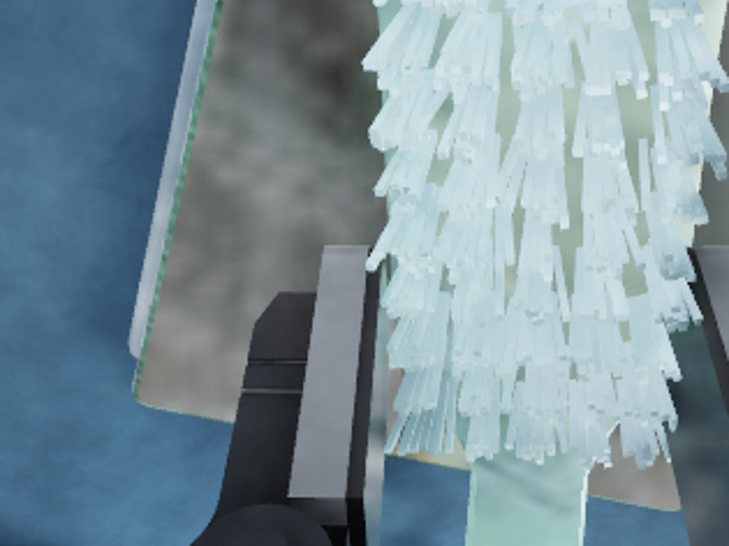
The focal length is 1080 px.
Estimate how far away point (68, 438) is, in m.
0.206
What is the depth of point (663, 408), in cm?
12.1
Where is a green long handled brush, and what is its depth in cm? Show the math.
Location: (505, 75)
Edge pixels: (391, 274), (687, 284)
Size in the image = sqrt((687 - 391)^2 + (284 - 274)^2) = 296 px
Actual size ≈ 3.2 cm
Depth = focal length * actual size / size in the image = 1080 * 3.2 / 296 = 11.7 cm
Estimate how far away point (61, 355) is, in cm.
19.2
